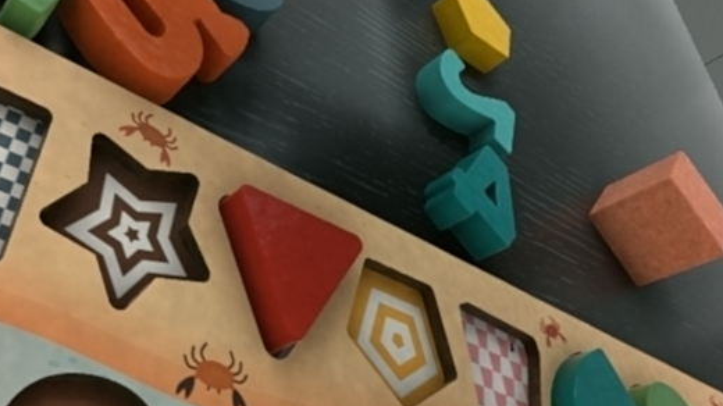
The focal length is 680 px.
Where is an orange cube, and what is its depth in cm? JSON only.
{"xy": [633, 210], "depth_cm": 26.7}
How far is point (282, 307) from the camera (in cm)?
13.7
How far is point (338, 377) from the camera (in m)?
0.147
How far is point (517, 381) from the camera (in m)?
0.194
